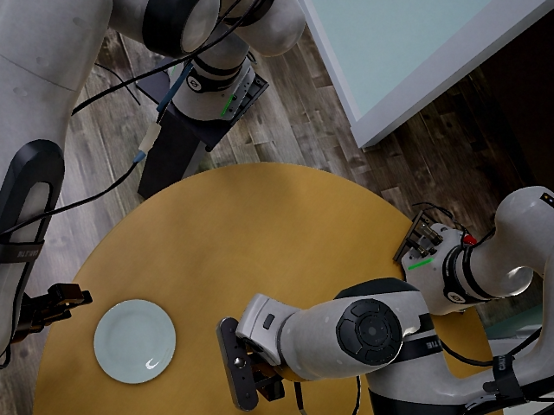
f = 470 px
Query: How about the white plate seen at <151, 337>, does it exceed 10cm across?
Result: Yes
